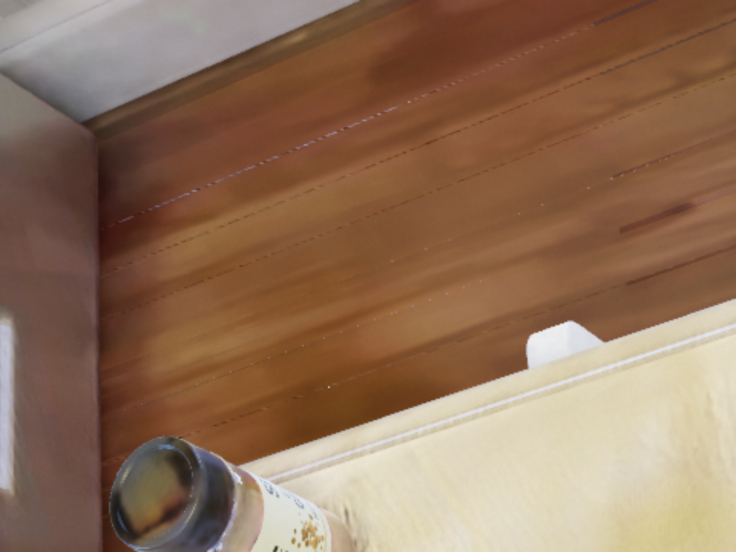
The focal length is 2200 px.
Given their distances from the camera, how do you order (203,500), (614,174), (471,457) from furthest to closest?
1. (614,174)
2. (471,457)
3. (203,500)

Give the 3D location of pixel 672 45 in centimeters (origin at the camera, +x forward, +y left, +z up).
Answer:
(205.7, -28.4, 21.6)

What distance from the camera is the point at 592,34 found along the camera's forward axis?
2.118 m

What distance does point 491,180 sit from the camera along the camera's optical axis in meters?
2.119

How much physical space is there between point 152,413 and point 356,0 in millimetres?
475

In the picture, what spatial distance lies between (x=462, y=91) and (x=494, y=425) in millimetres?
1342

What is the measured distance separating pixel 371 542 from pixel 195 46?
1513 millimetres

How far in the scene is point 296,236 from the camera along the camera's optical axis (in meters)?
2.237

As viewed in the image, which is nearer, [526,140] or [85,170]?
[526,140]

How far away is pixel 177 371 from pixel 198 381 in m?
0.033

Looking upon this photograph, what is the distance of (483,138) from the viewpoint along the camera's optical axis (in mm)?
2146

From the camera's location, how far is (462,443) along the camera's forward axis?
871 mm

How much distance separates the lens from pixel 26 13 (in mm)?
2299

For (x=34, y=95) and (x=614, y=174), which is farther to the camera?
(x=34, y=95)

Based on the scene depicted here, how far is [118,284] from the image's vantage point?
2.361m

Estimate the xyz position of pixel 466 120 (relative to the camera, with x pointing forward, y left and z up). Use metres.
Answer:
(2.166, -0.097, 0.153)

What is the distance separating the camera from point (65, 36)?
2320mm

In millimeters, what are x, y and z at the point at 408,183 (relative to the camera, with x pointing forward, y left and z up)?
(2179, -40, 92)

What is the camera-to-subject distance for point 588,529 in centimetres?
82.4

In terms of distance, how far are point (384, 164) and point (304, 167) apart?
0.334 feet

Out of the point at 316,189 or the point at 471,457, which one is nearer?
the point at 471,457

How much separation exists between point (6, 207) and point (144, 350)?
0.723 feet

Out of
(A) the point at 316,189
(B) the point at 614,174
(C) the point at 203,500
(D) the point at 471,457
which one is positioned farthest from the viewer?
(A) the point at 316,189
